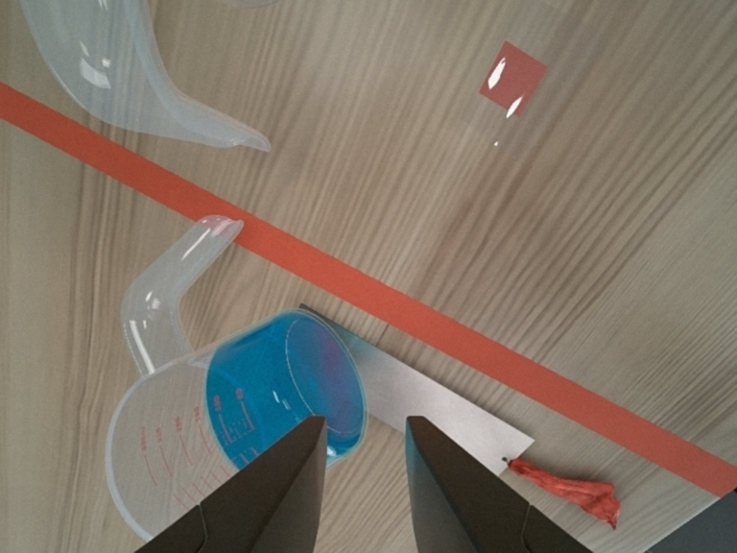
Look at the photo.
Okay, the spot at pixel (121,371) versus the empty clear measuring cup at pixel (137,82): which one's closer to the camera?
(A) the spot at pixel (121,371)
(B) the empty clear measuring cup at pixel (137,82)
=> (B) the empty clear measuring cup at pixel (137,82)
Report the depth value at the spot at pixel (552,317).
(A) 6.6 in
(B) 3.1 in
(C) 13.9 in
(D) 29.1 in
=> (A) 6.6 in
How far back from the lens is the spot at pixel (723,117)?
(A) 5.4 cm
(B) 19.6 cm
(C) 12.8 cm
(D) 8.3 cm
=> (C) 12.8 cm
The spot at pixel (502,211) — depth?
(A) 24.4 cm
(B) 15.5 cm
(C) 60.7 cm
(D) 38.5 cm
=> (B) 15.5 cm
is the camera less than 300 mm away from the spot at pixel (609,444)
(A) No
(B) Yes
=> (B) Yes
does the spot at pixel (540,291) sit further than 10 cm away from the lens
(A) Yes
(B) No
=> (A) Yes
